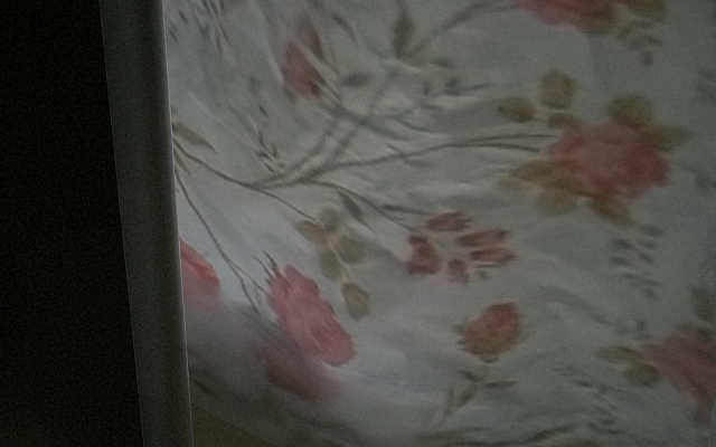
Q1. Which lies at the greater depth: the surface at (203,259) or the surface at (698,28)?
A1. the surface at (203,259)

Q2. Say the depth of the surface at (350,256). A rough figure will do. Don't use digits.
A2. one hundred twenty-six centimetres

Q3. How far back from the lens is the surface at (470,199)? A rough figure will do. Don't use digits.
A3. one hundred twenty-one centimetres

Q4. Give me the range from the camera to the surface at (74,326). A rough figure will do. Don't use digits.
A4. one hundred twenty-seven centimetres

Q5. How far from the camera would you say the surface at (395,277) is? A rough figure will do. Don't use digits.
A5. one hundred twenty-six centimetres

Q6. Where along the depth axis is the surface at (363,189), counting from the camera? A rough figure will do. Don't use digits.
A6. one hundred twenty-two centimetres

